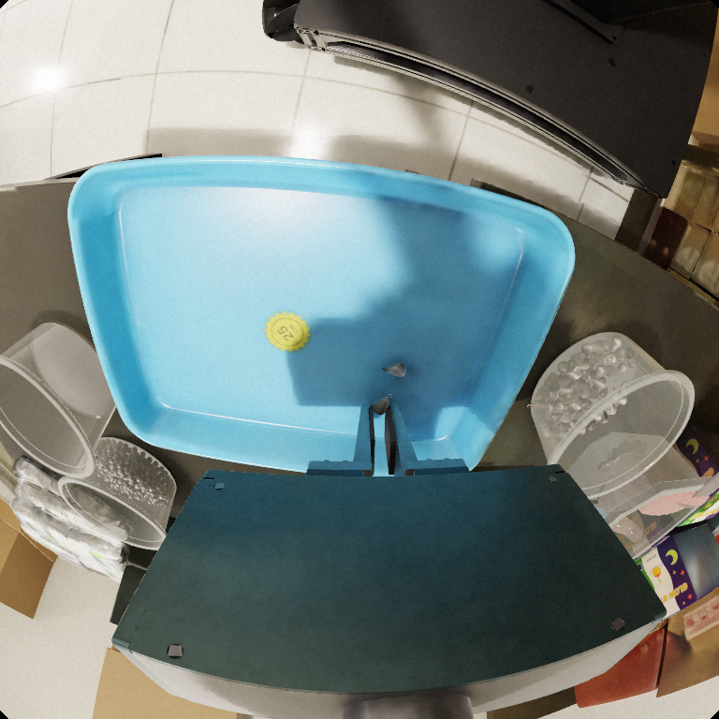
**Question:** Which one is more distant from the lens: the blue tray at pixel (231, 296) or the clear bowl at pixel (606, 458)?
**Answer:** clear bowl

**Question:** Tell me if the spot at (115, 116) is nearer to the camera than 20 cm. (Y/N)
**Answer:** N.

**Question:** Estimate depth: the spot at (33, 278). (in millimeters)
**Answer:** 167

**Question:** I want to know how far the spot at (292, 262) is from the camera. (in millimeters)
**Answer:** 169

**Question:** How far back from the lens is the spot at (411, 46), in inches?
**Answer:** 10.2

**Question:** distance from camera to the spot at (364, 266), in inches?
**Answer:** 6.7

